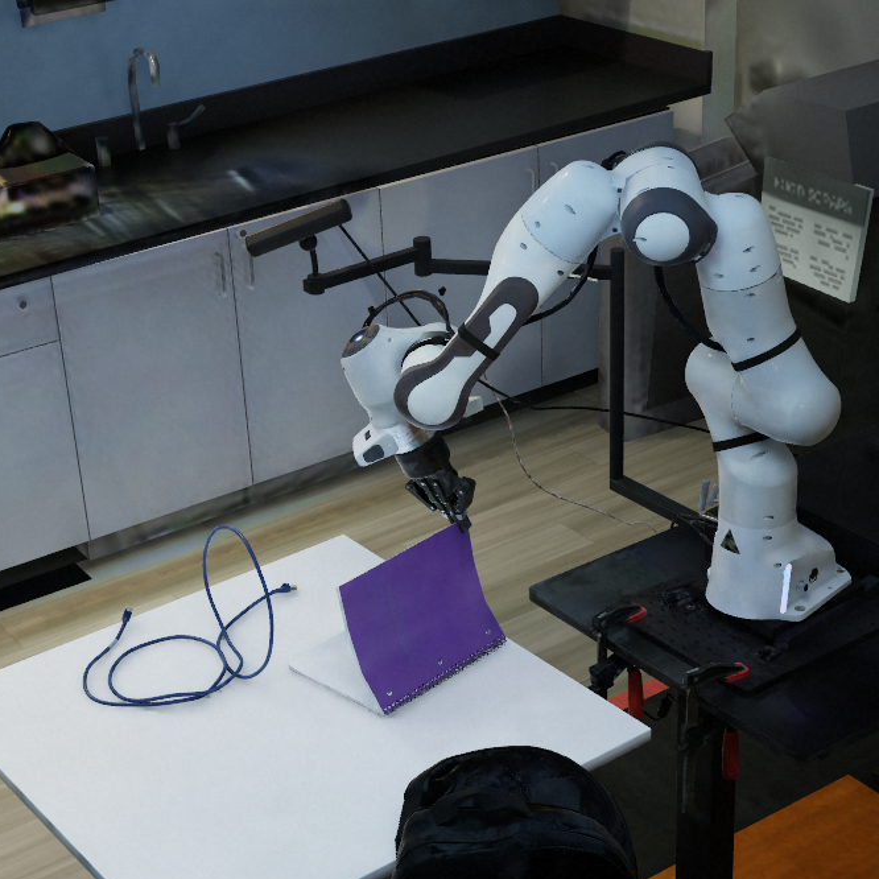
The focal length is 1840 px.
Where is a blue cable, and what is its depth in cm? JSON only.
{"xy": [213, 689], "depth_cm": 271.5}
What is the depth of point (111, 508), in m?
4.43
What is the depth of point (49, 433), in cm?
426.1
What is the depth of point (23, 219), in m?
4.22
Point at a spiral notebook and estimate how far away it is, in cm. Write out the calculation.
Pixel: (428, 591)
Edge pixels: (311, 680), (480, 583)
Apparent span = sqrt((480 - 311)^2 + (680 - 583)^2) = 195 px
Real span ≈ 29.6 cm
Depth = focal length * real span / apparent span = 1840 * 29.6 / 195 = 279.3 cm
